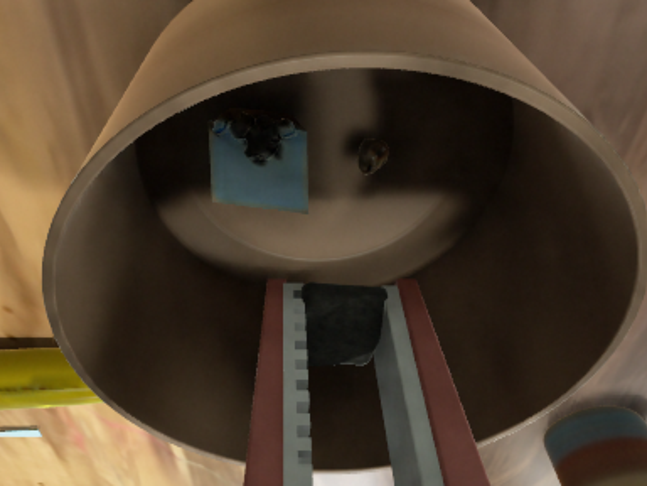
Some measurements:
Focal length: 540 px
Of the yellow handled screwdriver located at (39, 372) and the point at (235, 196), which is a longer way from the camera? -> The yellow handled screwdriver located at (39, 372).
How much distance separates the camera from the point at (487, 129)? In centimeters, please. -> 13 cm.
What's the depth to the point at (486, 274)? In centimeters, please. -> 14 cm.
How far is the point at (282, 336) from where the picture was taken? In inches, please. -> 4 in.
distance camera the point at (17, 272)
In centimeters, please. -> 16 cm.
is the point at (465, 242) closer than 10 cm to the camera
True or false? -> False.
